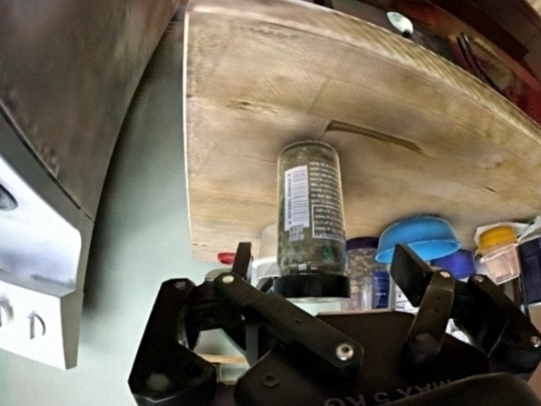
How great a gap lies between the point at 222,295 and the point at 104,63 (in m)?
0.51

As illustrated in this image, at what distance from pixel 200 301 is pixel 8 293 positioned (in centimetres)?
46.6

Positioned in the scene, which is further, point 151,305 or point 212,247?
point 151,305

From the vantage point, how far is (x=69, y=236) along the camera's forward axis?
0.41 meters

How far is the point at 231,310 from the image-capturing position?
106 millimetres

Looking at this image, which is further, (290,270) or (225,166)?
(225,166)

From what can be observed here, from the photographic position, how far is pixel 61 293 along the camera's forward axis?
0.34 meters

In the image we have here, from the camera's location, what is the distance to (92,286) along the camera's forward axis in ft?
1.65

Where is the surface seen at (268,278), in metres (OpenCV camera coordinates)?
(-0.002, 0.084, 0.305)

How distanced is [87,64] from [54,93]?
10.8 centimetres

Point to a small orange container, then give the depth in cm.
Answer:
(494,234), 33.3 cm

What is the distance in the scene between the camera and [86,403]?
1.295 feet

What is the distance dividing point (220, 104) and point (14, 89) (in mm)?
243

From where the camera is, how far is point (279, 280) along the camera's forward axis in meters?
0.16

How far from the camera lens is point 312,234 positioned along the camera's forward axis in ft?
0.53

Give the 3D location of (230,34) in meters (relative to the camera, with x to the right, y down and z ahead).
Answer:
(-0.018, -0.080, 0.115)

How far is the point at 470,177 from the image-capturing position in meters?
0.22

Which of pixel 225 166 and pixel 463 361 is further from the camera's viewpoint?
pixel 225 166

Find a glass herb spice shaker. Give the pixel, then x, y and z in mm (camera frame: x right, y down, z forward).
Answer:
(313, 222), at (25, 11, 164)
